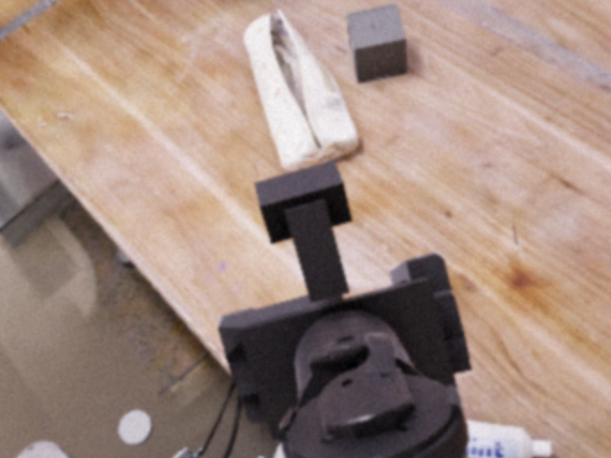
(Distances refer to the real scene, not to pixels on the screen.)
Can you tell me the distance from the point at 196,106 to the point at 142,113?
0.209 ft

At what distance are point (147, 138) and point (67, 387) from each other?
98.9 cm

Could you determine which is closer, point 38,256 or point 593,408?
point 593,408

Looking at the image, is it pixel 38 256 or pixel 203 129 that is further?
pixel 38 256

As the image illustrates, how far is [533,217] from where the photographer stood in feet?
2.358

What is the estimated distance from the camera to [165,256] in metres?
0.751

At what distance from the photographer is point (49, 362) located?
1675 mm

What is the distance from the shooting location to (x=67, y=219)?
6.150 feet

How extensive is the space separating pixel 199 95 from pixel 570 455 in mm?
524

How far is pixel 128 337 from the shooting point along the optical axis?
168.2 centimetres

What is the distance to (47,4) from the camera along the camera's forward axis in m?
0.976

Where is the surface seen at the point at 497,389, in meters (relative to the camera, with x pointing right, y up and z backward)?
(0.157, -0.133, -0.641)

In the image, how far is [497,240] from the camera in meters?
0.711

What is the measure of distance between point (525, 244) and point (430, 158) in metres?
0.129

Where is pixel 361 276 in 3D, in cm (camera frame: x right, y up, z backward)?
(5.1, -4.4, -71.1)

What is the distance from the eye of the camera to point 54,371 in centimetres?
166.2

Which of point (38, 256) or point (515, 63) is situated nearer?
point (515, 63)
